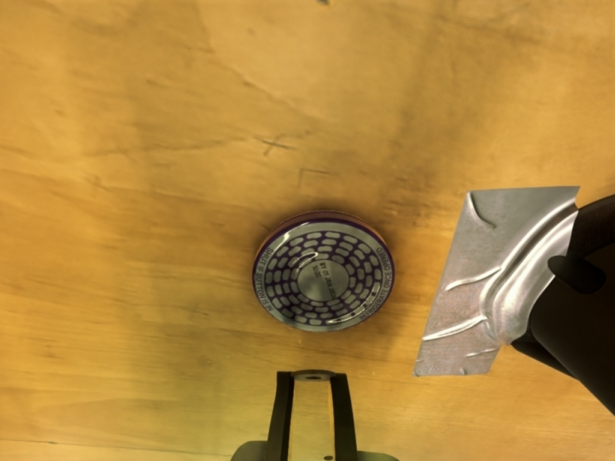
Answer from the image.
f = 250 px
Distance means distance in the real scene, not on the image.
What's the spatial distance between point column 475, row 13 and point column 563, row 369? Tell me briefly.
Around 160 mm.
So how far away from us is point column 223, row 398 in this picture? Tell me briefly.
Somewhere near 171 mm.
Camera-to-point column 69, row 110 range? Tell me briefly.
That's 89 mm.
Estimate the camera's range to point column 563, row 369. Tell me briefly.
Looks like 122 mm.
Tell which is farther away: point column 462, row 442 or point column 479, row 133. Tell me briefly.
point column 462, row 442
